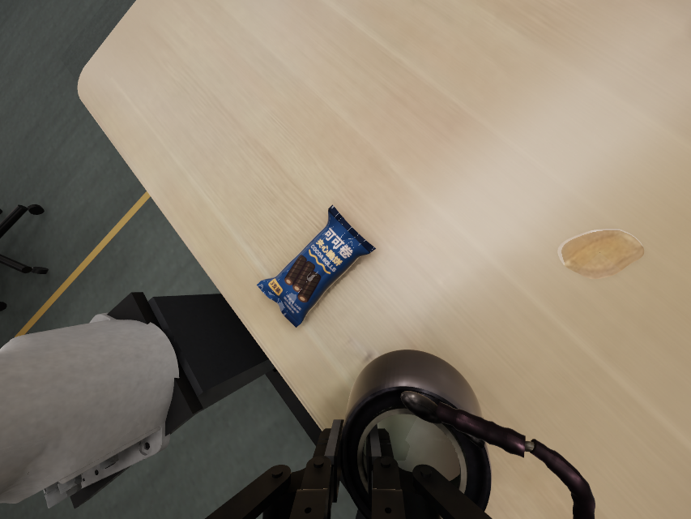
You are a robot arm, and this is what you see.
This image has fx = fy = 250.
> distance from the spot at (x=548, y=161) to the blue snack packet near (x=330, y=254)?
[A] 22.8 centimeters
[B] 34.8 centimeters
A
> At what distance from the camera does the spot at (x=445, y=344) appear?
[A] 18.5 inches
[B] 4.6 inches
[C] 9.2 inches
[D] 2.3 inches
C
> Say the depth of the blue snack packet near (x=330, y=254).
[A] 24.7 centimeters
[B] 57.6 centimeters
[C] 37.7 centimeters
A
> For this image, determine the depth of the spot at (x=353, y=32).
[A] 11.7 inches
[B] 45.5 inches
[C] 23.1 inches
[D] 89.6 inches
A
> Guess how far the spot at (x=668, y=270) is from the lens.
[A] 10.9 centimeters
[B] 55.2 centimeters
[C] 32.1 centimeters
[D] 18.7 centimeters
D
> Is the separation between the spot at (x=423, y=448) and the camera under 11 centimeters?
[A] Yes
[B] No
B
